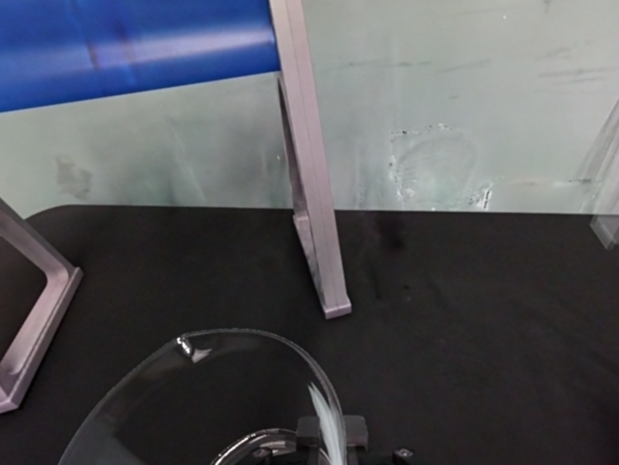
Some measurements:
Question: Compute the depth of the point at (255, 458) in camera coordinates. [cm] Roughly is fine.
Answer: It's about 10 cm away.

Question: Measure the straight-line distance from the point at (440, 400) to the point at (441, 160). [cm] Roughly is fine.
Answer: It comes to 26 cm.

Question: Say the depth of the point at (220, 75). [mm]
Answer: Maybe 230 mm.

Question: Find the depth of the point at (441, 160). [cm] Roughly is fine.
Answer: The point at (441, 160) sits about 39 cm away.

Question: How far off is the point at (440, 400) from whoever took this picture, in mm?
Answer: The depth is 242 mm.

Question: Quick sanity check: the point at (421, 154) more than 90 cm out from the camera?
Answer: no

